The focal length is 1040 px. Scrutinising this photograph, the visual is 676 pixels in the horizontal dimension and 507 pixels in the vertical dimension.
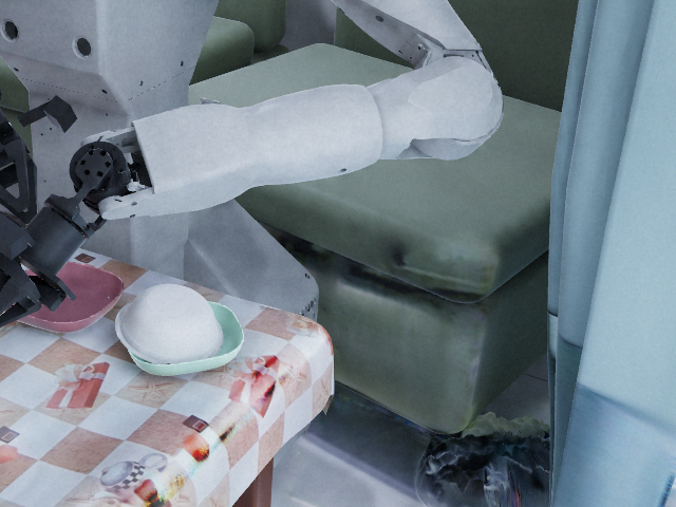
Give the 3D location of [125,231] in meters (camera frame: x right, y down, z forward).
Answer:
(-0.317, -0.032, 1.551)

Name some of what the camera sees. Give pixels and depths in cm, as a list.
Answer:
- white bowl (163, 334): 124.3 cm
- green dish (228, 330): 133.4 cm

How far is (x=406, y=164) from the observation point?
6.673ft

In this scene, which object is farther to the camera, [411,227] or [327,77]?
[327,77]

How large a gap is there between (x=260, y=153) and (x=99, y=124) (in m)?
0.424

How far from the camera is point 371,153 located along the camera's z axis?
1212 millimetres

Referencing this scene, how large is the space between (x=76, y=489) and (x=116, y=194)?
0.311m

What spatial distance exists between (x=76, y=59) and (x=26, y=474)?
568 millimetres

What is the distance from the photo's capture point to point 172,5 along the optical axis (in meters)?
1.478

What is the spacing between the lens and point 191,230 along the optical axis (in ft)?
5.904

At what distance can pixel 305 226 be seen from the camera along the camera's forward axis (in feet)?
6.303

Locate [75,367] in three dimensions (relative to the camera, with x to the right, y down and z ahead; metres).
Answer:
(-0.320, 0.138, 1.267)

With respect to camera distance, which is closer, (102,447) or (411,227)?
(102,447)

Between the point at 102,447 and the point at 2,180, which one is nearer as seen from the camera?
the point at 102,447

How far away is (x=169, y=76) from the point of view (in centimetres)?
152.0

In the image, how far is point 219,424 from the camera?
1.184 m

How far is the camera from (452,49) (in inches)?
49.97

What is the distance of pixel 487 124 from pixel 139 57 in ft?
1.655
